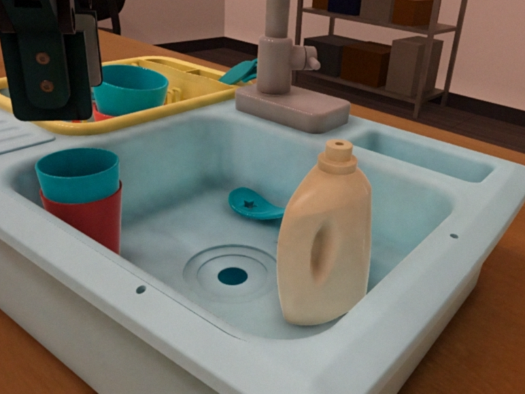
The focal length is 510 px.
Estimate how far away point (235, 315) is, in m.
0.275
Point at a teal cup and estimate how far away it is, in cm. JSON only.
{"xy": [80, 177], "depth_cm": 25.6}
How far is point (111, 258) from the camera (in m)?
0.210
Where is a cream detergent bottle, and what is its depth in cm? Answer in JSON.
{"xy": [323, 274], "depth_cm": 25.9}
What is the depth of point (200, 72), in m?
0.479
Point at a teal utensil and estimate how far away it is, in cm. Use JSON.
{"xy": [246, 67], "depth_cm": 42.5}
